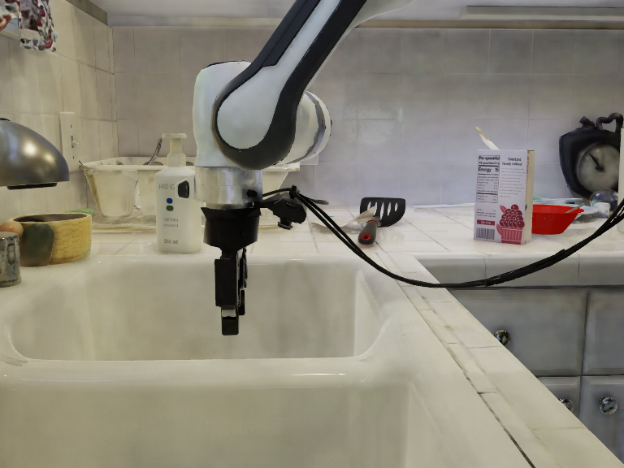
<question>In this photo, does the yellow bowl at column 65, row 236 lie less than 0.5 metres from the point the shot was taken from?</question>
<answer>Nope</answer>
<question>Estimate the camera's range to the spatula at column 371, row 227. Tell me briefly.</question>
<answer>Roughly 1.140 metres from the viewpoint.</answer>
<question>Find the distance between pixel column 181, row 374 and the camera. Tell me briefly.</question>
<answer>That's 0.593 metres.</answer>
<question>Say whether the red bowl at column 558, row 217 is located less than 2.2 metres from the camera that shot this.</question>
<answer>Yep</answer>
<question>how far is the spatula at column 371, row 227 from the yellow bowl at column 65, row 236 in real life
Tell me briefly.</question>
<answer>0.526 metres or so.</answer>
